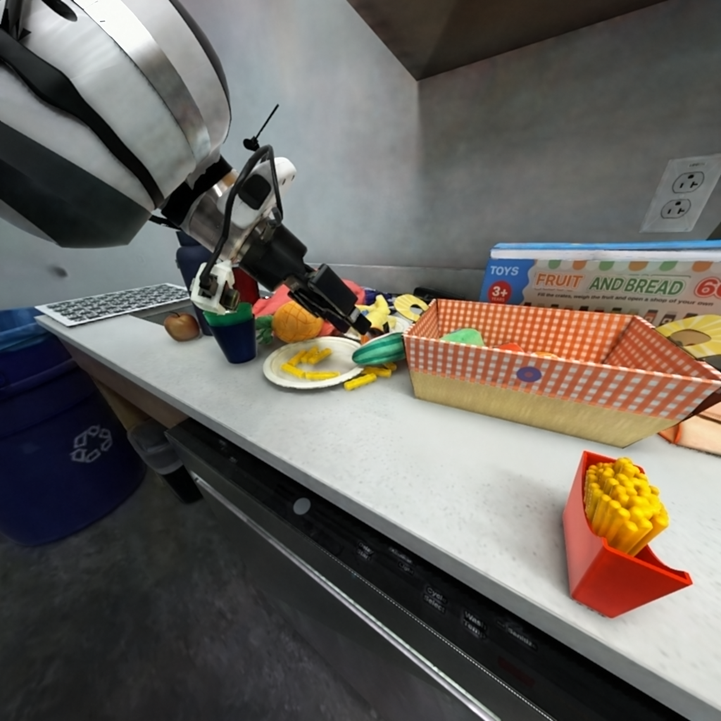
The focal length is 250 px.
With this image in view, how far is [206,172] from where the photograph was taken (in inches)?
9.30

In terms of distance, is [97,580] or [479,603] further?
[97,580]

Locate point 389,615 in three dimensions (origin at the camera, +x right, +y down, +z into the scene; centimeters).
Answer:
(2.6, 23.4, 22.9)

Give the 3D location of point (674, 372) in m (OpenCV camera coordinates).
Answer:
(0.300, 0.012, 0.239)

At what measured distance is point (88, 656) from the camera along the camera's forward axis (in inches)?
29.04

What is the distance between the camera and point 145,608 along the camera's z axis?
82.7 centimetres

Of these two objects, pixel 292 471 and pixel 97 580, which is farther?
pixel 97 580

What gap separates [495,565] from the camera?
0.18 meters

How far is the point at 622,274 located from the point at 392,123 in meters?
0.61

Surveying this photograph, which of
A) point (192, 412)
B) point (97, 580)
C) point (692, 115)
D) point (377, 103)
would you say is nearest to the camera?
point (192, 412)

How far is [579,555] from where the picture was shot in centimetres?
15.8

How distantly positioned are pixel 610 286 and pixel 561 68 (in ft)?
1.45

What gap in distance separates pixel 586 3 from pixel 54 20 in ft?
2.18

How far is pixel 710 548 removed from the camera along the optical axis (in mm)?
182

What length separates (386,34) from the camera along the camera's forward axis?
423mm

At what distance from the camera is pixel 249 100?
2.581 feet

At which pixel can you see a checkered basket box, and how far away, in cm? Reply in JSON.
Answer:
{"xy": [657, 376], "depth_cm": 20.1}

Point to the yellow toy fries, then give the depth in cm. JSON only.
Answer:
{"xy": [631, 522], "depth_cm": 13.3}

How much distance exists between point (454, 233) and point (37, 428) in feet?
4.90

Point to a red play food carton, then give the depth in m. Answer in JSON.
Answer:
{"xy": [589, 573], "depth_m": 0.142}
